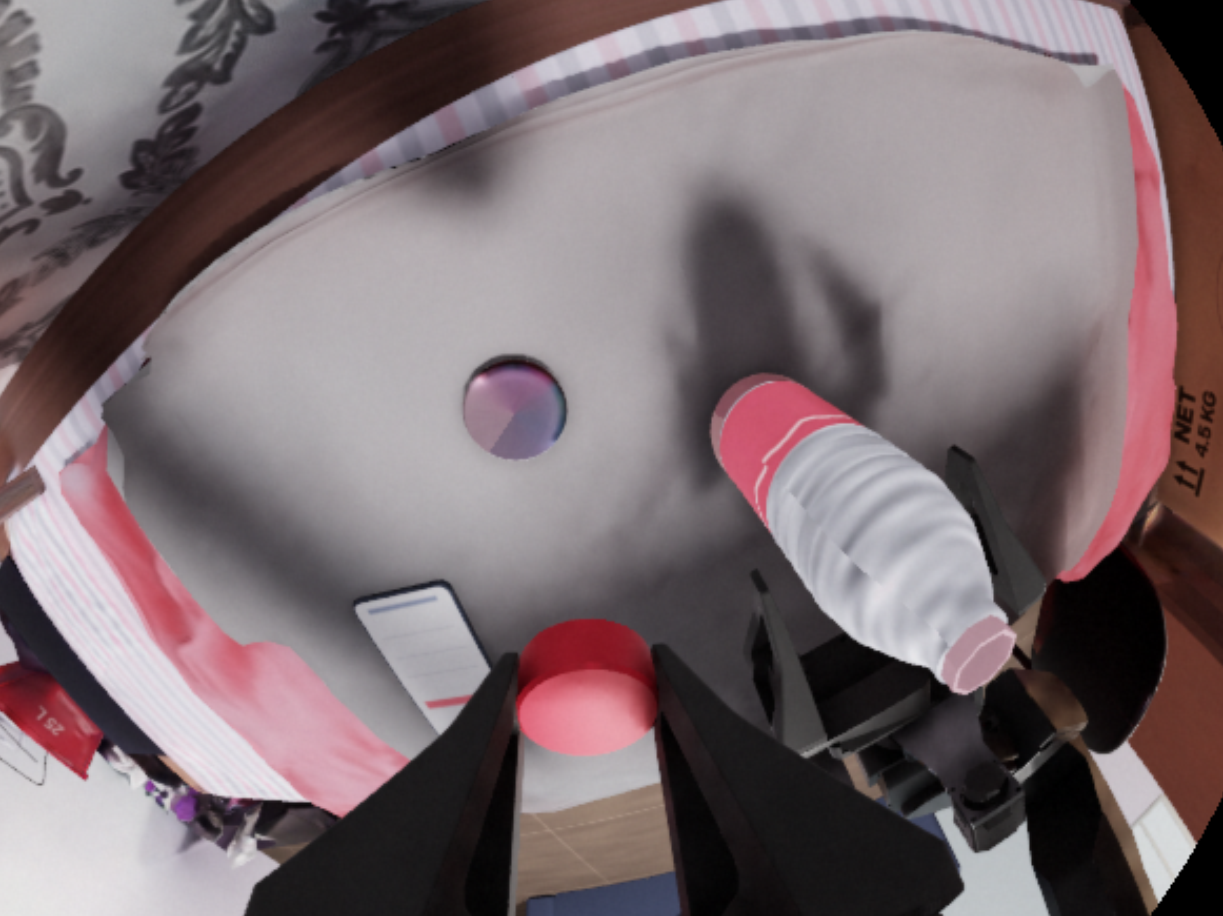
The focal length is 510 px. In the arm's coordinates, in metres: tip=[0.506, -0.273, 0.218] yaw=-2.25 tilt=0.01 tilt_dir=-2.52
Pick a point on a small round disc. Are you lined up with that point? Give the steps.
Small round disc: pixel (516, 403)
Spot straight below the gripper: (563, 418)
Error right in the picture ≈ -0.023 m
Error up in the picture ≈ 0.011 m
Picture right, in the arm's axes = (cos(yaw), sin(yaw)) = (cos(-2.25), sin(-2.25)) = (-0.628, -0.778)
Picture up, in the arm's axes = (-sin(yaw), cos(yaw)) = (0.778, -0.628)
Move = error right × picture right + error up × picture up = -0.023 × (-0.628, -0.778) + 0.011 × (0.778, -0.628) = (0.023, 0.011) m
Target = tip + move = (0.506, -0.273) + (0.023, 0.011) = (0.529, -0.262) m
Length of the move = √(0.023² + 0.011²) = 0.025 m
Lined up (within 0.02 m)? 0.025 ≥ 0.02, so no
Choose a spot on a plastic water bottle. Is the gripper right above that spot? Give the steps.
Plastic water bottle: pixel (847, 479)
Spot straight below the gripper: (563, 418)
Error right in the picture ≈ 0.093 m
Error up in the picture ≈ 0.012 m, ignoring height (the point only appears below the landing spot because of the viewpoint)
Picture right, in the arm's axes = (cos(yaw), sin(yaw)) = (cos(-2.25), sin(-2.25)) = (-0.628, -0.778)
Picture up, in the arm's axes = (-sin(yaw), cos(yaw)) = (0.778, -0.628)
Move = error right × picture right + error up × picture up = 0.093 × (-0.628, -0.778) + 0.012 × (0.778, -0.628) = (-0.049, -0.080) m
Target = tip + move = (0.506, -0.273) + (-0.049, -0.080) = (0.457, -0.353) m
Length of the move = √((-0.049)² + (-0.080)²) = 0.094 m
Lined up (within 0.02 m)? 0.094 ≥ 0.02, so no
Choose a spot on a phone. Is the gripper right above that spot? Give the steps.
Phone: pixel (403, 630)
Spot straight below the gripper: (563, 418)
Error right in the picture ≈ -0.117 m
Error up in the picture ≈ -0.142 m
Picture right, in the arm's axes = (cos(yaw), sin(yaw)) = (cos(-2.25), sin(-2.25)) = (-0.628, -0.778)
Picture up, in the arm's axes = (-sin(yaw), cos(yaw)) = (0.778, -0.628)
Move = error right × picture right + error up × picture up = -0.117 × (-0.628, -0.778) + (-0.142) × (0.778, -0.628) = (-0.037, 0.180) m
Target = tip + move = (0.506, -0.273) + (-0.037, 0.180) = (0.469, -0.093) m
Length of the move = √((-0.037)² + 0.180²) = 0.184 m
Lined up (within 0.02 m)? 0.184 ≥ 0.02, so no
